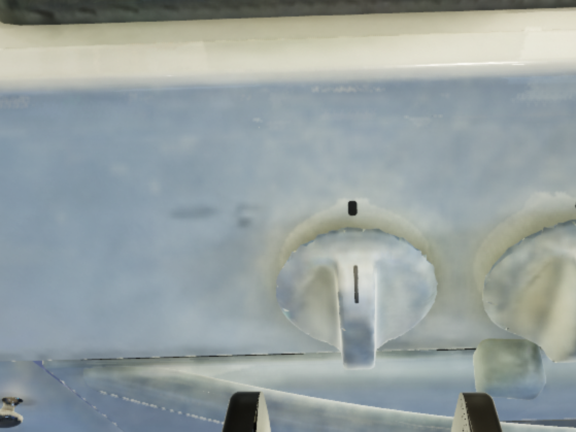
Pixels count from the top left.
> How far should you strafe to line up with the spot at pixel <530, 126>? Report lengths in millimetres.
49 millimetres right
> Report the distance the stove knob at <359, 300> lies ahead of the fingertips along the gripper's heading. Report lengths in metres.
~0.04 metres
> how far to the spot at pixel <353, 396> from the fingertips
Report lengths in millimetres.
~163 millimetres
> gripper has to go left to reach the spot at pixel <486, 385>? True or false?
false
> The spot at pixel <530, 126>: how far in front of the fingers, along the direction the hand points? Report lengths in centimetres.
~6 centimetres
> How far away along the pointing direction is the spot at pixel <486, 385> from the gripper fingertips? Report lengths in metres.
~0.05 metres
